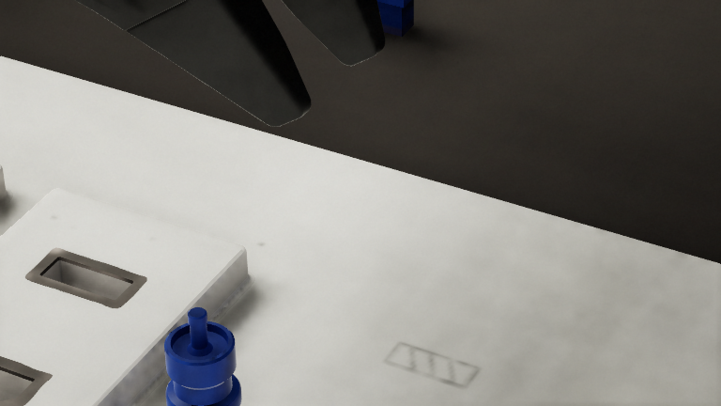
- deeper of pixel [620, 250] and the small blue stepped cylinder at [192, 377]: Pixel [620, 250].
- pixel [648, 84] range from camera: 54.2 cm.
- pixel [467, 37] distance from viewpoint: 56.2 cm.
